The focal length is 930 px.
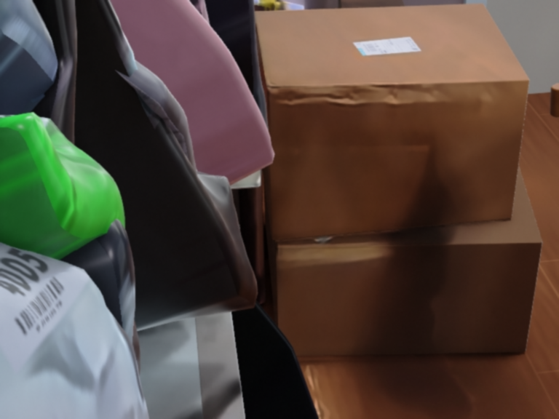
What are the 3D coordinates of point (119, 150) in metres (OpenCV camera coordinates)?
(-0.081, -0.030, 0.474)

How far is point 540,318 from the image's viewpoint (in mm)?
2190

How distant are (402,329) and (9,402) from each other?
6.152 ft

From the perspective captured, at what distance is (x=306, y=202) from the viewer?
1915 mm

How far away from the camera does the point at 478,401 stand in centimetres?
196.3

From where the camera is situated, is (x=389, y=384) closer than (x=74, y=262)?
No

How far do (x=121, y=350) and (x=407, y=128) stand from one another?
63.25 inches

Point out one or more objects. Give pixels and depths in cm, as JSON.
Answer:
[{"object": "large brown carton", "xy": [345, 84], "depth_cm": 179.1}]

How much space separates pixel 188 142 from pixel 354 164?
54.30 inches

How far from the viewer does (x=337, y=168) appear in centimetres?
188.1

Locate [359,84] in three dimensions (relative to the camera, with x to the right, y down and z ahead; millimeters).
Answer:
(153, -240, 1792)

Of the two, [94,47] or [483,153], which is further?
[483,153]

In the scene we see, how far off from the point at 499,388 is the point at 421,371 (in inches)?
6.66

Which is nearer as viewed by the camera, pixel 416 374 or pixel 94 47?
pixel 94 47

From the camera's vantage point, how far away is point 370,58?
1899 millimetres

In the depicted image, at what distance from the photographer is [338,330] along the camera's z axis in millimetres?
2055

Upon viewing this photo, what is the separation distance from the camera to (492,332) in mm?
2057

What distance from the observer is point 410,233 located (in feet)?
6.456
